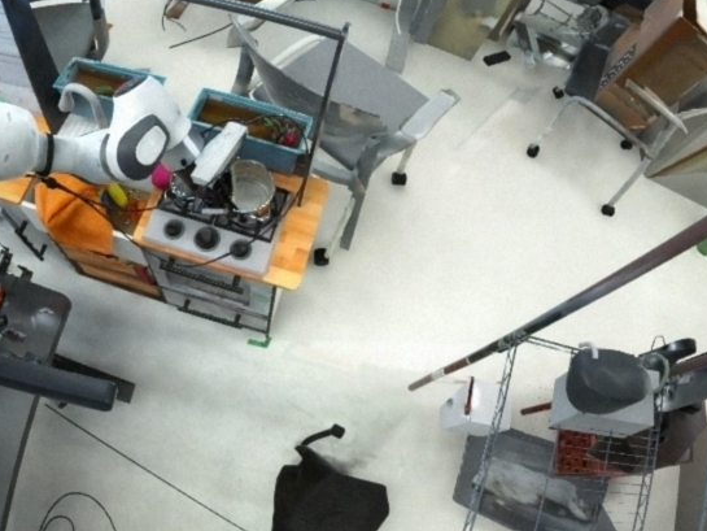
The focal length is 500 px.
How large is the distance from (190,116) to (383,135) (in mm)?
481

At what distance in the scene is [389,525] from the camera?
1.455 metres

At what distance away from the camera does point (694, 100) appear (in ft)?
5.499

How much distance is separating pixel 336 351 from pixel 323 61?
0.945 metres

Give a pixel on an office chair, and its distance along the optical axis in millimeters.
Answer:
(378, 101), 1489 millimeters

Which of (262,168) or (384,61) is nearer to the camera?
(262,168)

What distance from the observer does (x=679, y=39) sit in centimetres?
133.0

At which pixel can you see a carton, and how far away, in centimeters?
(651, 55), 144.3 centimeters

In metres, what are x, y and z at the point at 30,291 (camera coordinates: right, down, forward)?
(-0.626, 0.045, 0.828)

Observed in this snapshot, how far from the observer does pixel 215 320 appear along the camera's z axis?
4.653 feet

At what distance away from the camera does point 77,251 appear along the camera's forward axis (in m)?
1.259

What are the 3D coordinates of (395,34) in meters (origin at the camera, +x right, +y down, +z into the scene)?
(0.192, -1.109, 2.219)

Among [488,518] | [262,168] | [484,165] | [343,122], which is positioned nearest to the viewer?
[262,168]

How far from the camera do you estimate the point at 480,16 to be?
2035 millimetres

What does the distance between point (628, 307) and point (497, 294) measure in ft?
2.219

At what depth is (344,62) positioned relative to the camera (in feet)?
5.004

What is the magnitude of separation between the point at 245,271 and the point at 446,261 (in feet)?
3.191

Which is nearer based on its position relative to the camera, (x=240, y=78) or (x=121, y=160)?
(x=121, y=160)

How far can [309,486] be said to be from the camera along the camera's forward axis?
1373mm
